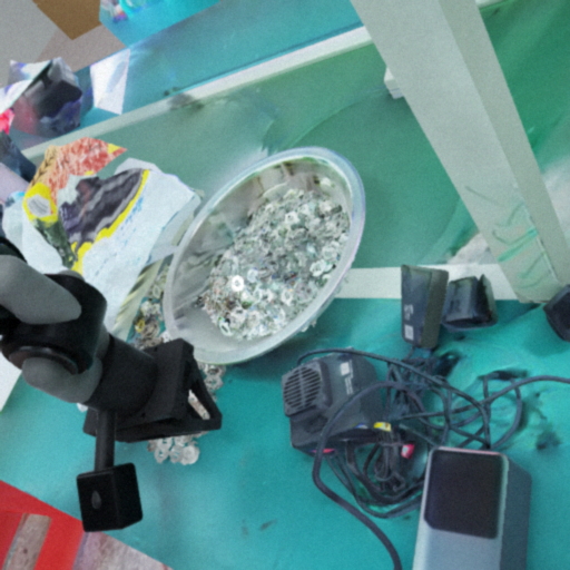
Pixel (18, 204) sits 85.5 cm from the camera.
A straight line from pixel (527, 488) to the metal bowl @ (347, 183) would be 32.1 cm long.
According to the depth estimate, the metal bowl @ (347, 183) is 55.3 cm from the camera.
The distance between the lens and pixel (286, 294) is 58.8 cm.
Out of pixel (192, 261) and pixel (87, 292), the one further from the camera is pixel (192, 261).
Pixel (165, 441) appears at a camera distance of 61.8 cm.
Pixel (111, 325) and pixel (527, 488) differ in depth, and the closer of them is pixel (527, 488).
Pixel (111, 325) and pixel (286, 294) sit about 24.6 cm from each other.
